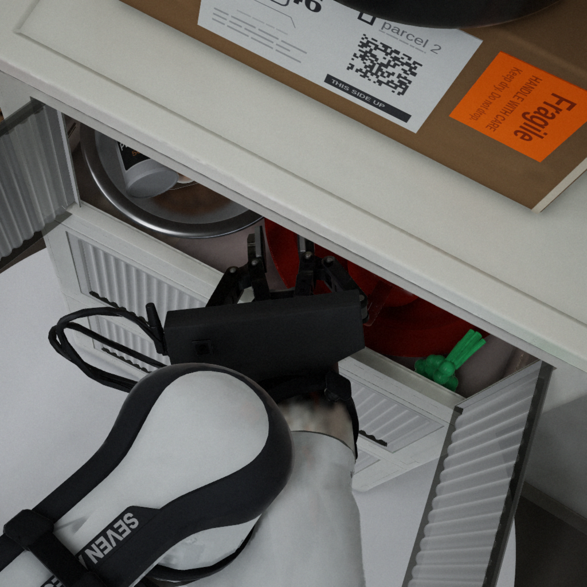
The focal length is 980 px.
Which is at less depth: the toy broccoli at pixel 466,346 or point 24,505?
the toy broccoli at pixel 466,346
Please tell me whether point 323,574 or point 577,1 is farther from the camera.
point 323,574
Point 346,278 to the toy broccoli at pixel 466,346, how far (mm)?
146 mm
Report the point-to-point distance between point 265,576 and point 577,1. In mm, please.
370 mm
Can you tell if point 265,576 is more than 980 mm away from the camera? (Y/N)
N
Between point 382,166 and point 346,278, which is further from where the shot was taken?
point 346,278
